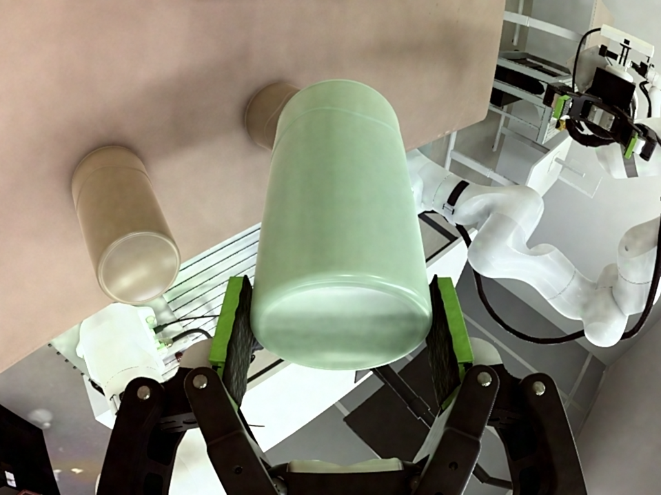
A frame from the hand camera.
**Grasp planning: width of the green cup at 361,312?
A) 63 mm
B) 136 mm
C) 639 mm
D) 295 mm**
A) 63 mm

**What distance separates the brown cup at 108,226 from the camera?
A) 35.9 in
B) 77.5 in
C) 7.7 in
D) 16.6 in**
C) 7.7 in

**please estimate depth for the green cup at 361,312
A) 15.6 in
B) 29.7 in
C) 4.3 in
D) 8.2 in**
C) 4.3 in

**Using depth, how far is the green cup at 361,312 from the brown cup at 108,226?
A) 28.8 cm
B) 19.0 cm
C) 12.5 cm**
B) 19.0 cm

